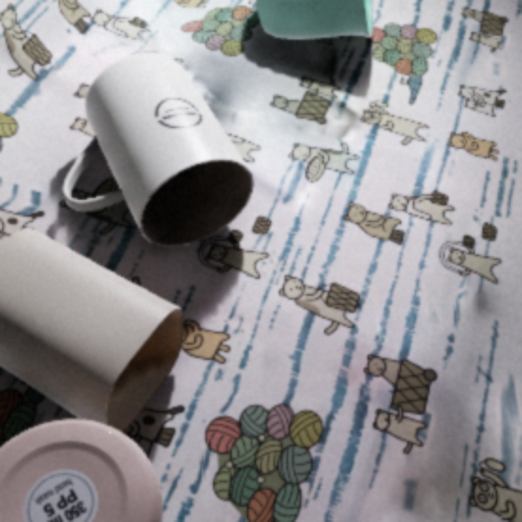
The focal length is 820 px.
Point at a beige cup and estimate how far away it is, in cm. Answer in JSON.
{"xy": [98, 366], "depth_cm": 41.1}
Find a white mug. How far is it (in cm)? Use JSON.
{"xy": [164, 134], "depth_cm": 50.9}
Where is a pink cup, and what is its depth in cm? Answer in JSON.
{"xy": [83, 521], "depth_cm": 33.7}
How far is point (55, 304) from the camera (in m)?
0.430
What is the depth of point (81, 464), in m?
0.352
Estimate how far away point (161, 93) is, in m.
0.532
